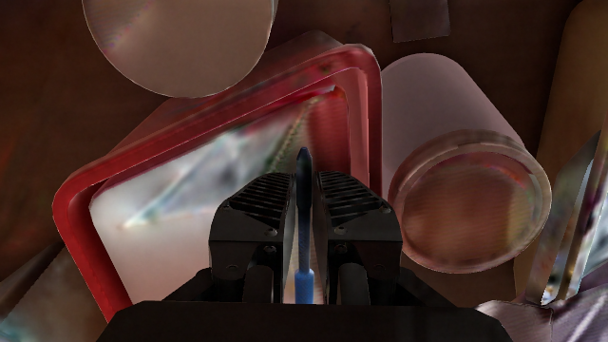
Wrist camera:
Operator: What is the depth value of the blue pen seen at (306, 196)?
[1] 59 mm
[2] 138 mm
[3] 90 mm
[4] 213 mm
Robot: 4
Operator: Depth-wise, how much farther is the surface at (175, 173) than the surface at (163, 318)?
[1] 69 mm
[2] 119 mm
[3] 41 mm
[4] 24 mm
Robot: 2
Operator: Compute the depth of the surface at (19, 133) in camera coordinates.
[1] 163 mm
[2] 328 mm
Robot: 2
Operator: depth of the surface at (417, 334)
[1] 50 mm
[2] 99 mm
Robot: 2
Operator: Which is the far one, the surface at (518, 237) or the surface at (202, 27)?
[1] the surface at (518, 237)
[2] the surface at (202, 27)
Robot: 1
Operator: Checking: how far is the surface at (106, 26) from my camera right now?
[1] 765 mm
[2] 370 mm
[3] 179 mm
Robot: 3
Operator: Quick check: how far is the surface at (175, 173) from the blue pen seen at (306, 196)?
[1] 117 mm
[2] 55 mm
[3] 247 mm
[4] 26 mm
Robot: 2
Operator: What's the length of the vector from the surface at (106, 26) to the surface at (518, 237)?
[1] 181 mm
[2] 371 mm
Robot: 1
